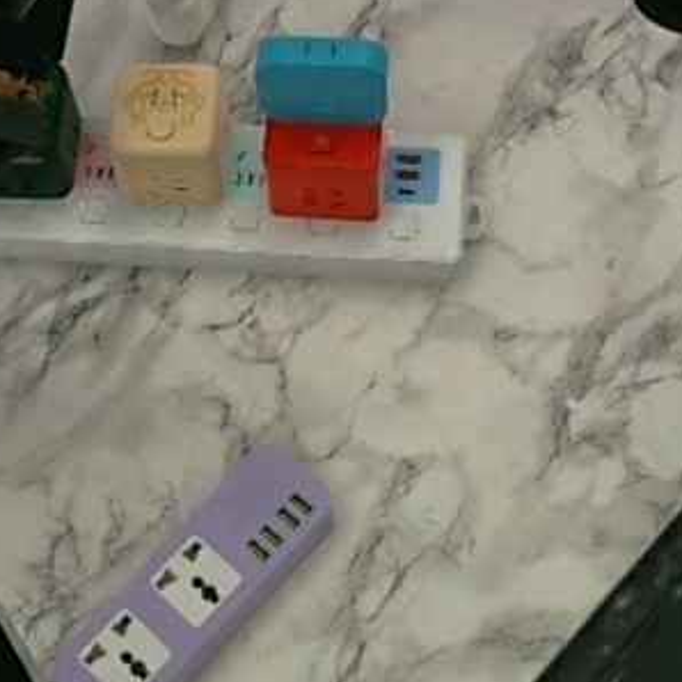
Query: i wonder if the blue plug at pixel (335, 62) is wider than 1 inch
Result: Yes
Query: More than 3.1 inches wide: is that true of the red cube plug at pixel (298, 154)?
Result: No
